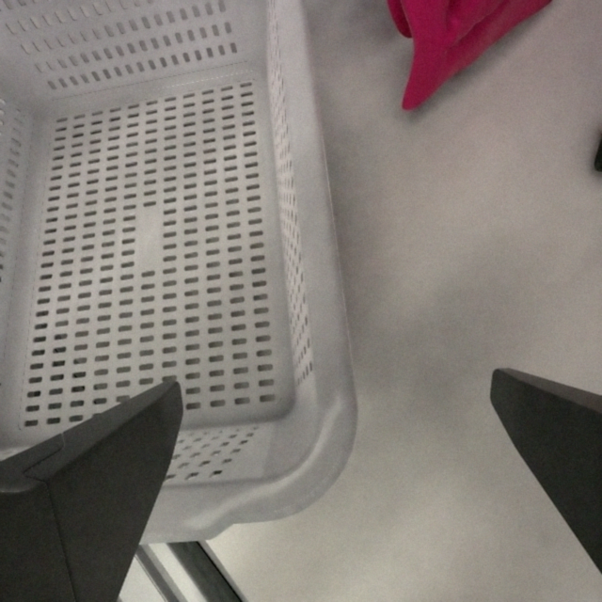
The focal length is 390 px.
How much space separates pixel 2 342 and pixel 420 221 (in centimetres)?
30.1

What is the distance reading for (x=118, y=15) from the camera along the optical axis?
11.05 inches

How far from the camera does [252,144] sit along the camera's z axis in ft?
1.028

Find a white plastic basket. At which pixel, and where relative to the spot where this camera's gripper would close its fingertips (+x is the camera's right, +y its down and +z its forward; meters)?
[285, 90], offset (-0.018, -0.126, 0.077)

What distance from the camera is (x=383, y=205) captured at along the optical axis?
0.931ft

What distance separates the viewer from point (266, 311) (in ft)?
0.898

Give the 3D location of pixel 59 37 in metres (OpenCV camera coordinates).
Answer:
(-0.230, -0.252, 0.377)

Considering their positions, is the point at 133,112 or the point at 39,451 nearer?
the point at 39,451

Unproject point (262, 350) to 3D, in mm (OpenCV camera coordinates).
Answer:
(-26, 33, 266)

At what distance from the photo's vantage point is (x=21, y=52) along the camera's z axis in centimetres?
29.7

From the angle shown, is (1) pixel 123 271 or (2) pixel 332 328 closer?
(2) pixel 332 328

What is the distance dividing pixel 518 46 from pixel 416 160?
0.413 ft

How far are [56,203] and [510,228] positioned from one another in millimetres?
336

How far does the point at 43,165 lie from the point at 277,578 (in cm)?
34.7

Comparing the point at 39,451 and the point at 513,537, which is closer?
the point at 39,451

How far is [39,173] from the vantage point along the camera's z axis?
320 mm

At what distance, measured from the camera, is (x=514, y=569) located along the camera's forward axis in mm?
214

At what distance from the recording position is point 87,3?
10.75 inches
